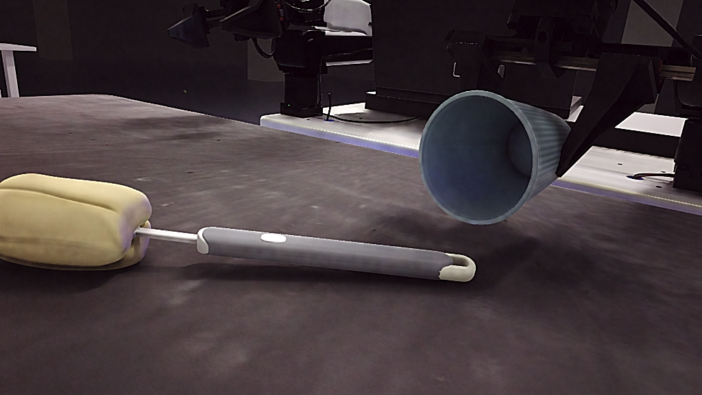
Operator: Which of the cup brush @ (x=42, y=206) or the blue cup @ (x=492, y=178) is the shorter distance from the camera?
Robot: cup brush
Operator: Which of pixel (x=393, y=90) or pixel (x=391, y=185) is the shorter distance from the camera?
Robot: pixel (x=391, y=185)
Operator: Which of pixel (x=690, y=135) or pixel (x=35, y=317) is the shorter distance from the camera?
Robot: pixel (x=35, y=317)
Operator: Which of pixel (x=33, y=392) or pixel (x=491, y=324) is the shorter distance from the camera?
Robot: pixel (x=33, y=392)
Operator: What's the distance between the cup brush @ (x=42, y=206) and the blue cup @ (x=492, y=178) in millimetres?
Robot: 296
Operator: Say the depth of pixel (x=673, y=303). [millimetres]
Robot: 272
